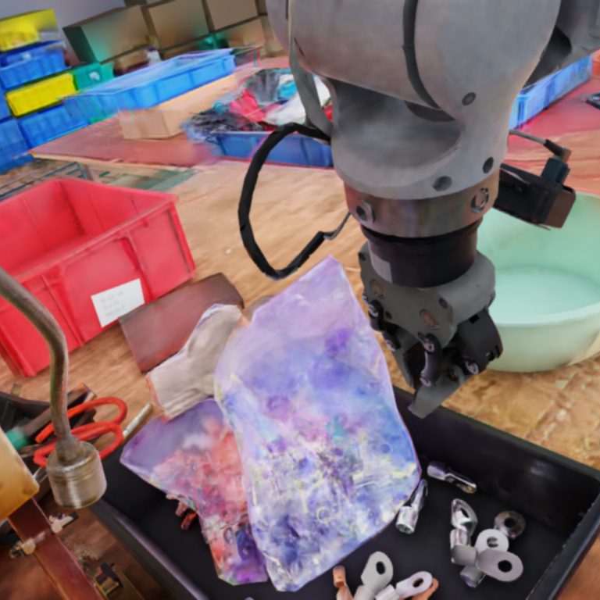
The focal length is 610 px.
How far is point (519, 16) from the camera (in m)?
0.208
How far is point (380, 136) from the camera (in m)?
0.286
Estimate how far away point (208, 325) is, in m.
0.604
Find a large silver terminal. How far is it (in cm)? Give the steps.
Position in the image: (494, 557)
Edges: (452, 553), (522, 571)
Apparent size = sqrt((522 - 452)**2 + (571 - 553)**2) = 72 px
Actual size ~ 4.7 cm
Distance = focal length * actual size / apparent size = 610 * 4.7 / 72 = 39.8 cm
